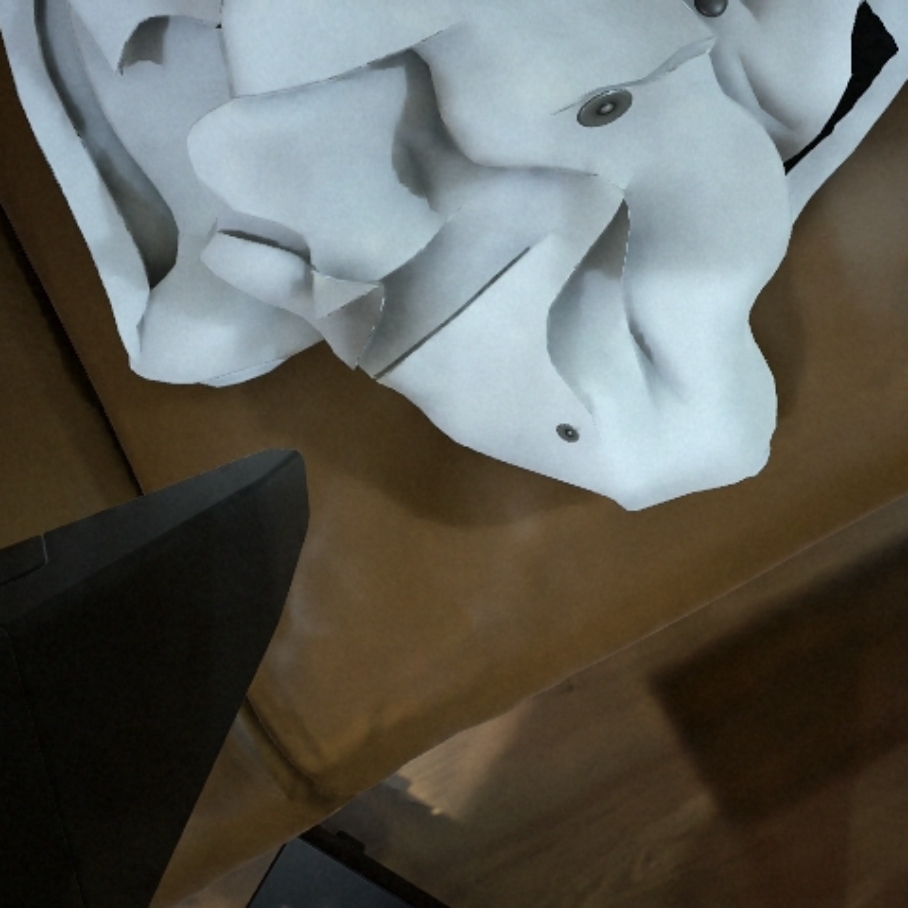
- How far left or right should I steer the arm to line up with the spot at pixel (309,233) in m?
= left 0.077
- fingertips—the spot at pixel (78,400) distance in m?
= 0.313
- how far ahead of the gripper tips is the spot at pixel (309,233) along its axis
In m, please.
= 0.124
- The spot at pixel (530,420): left or right of the hand?
= left
